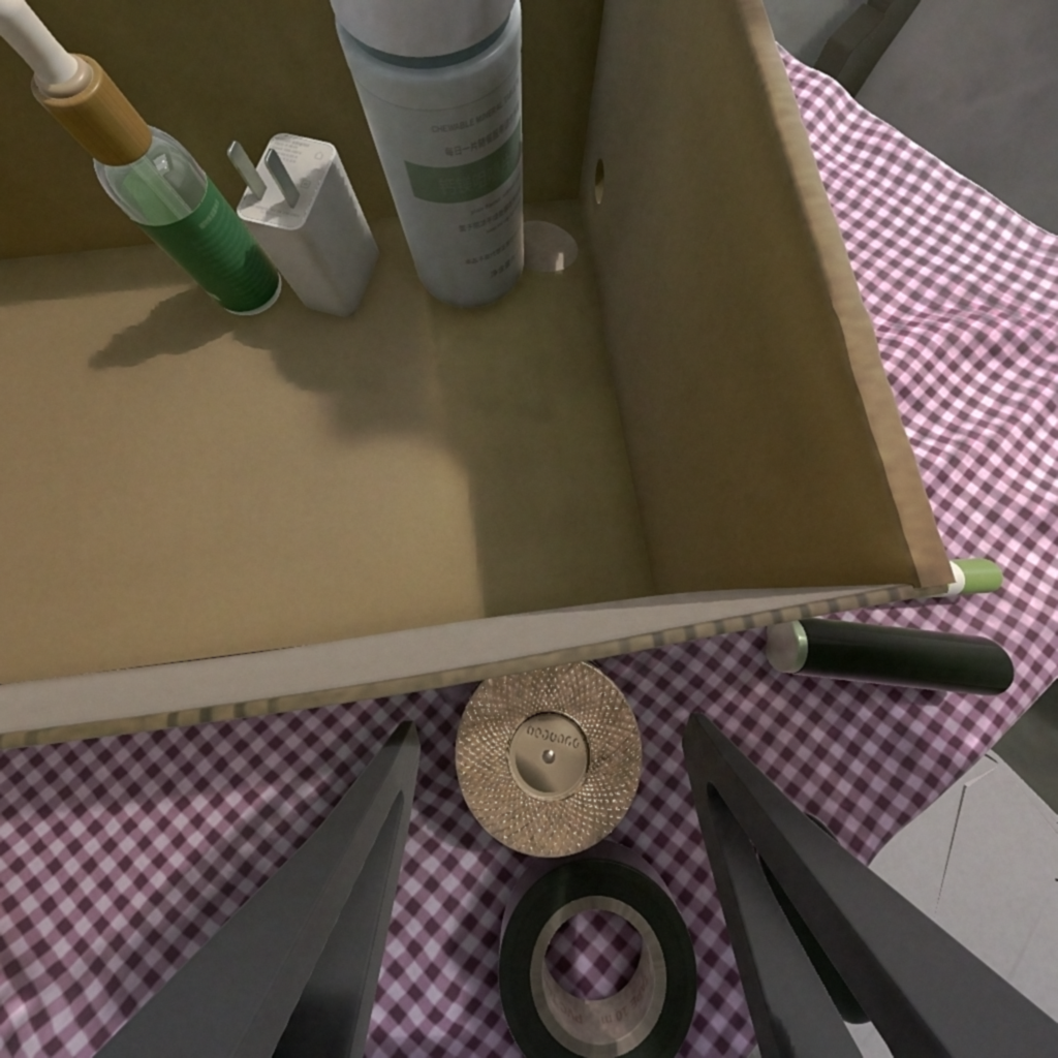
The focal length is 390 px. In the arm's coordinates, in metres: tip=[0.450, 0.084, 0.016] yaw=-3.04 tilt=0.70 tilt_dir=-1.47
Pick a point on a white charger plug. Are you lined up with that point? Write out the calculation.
White charger plug: pixel (300, 173)
Spot straight below the gripper: (549, 724)
Offset right in the image ~ -0.089 m
Offset up in the image ~ 0.188 m
Image right, in the arm's axes = (cos(yaw), sin(yaw)) = (cos(-3.04), sin(-3.04)) = (-0.995, -0.101)
Image up, in the arm's axes = (-sin(yaw), cos(yaw)) = (0.101, -0.995)
Move = offset right * image right + offset up * image up = -0.089 * (-0.995, -0.101) + 0.188 * (0.101, -0.995) = (0.108, -0.178) m
Target = tip + move = (0.450, 0.084) + (0.108, -0.178) = (0.558, -0.094) m
Distance to move = sqrt(0.108**2 + (-0.178)**2) = 0.208 m
Lined up (within 0.02 m)? 0.208 >= 0.02, so no
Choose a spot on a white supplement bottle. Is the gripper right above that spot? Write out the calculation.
White supplement bottle: pixel (465, 246)
Spot straight below the gripper: (549, 724)
Offset right in the image ~ -0.030 m
Offset up in the image ~ 0.167 m
Image right, in the arm's axes = (cos(yaw), sin(yaw)) = (cos(-3.04), sin(-3.04)) = (-0.995, -0.101)
Image up, in the arm's axes = (-sin(yaw), cos(yaw)) = (0.101, -0.995)
Move = offset right * image right + offset up * image up = -0.030 * (-0.995, -0.101) + 0.167 * (0.101, -0.995) = (0.047, -0.163) m
Target = tip + move = (0.450, 0.084) + (0.047, -0.163) = (0.497, -0.079) m
Distance to move = sqrt(0.047**2 + (-0.163)**2) = 0.170 m
Lined up (within 0.02 m)? 0.170 >= 0.02, so no
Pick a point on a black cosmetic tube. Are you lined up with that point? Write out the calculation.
Black cosmetic tube: pixel (814, 656)
Spot straight below the gripper: (549, 724)
Offset right in the image ~ 0.092 m
Offset up in the image ~ 0.016 m
Image right, in the arm's axes = (cos(yaw), sin(yaw)) = (cos(-3.04), sin(-3.04)) = (-0.995, -0.101)
Image up, in the arm's axes = (-sin(yaw), cos(yaw)) = (0.101, -0.995)
Move = offset right * image right + offset up * image up = 0.092 * (-0.995, -0.101) + 0.016 * (0.101, -0.995) = (-0.090, -0.025) m
Target = tip + move = (0.450, 0.084) + (-0.090, -0.025) = (0.360, 0.059) m
Distance to move = sqrt((-0.090)**2 + (-0.025)**2) = 0.093 m
Lined up (within 0.02 m)? 0.093 >= 0.02, so no
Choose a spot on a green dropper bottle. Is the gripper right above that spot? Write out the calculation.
Green dropper bottle: pixel (176, 186)
Spot straight below the gripper: (549, 724)
Offset right in the image ~ -0.124 m
Offset up in the image ~ 0.171 m
Image right, in the arm's axes = (cos(yaw), sin(yaw)) = (cos(-3.04), sin(-3.04)) = (-0.995, -0.101)
Image up, in the arm's axes = (-sin(yaw), cos(yaw)) = (0.101, -0.995)
Move = offset right * image right + offset up * image up = -0.124 * (-0.995, -0.101) + 0.171 * (0.101, -0.995) = (0.141, -0.158) m
Target = tip + move = (0.450, 0.084) + (0.141, -0.158) = (0.591, -0.074) m
Distance to move = sqrt(0.141**2 + (-0.158)**2) = 0.212 m
Lined up (within 0.02 m)? 0.212 >= 0.02, so no
